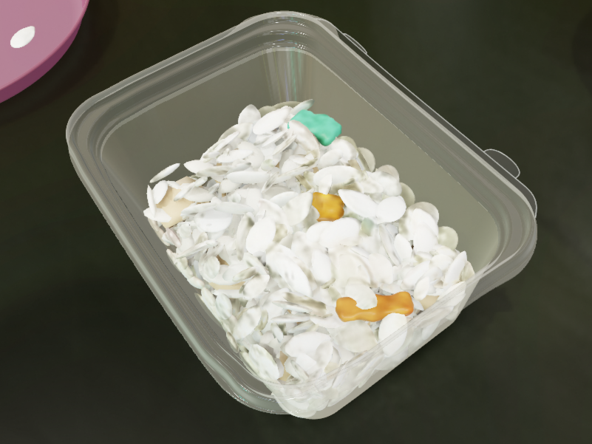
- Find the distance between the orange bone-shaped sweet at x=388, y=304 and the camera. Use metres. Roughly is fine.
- 0.30 meters
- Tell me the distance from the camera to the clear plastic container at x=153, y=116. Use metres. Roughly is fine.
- 0.35 meters
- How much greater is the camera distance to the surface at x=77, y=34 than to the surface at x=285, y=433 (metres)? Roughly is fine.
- 0.17 meters
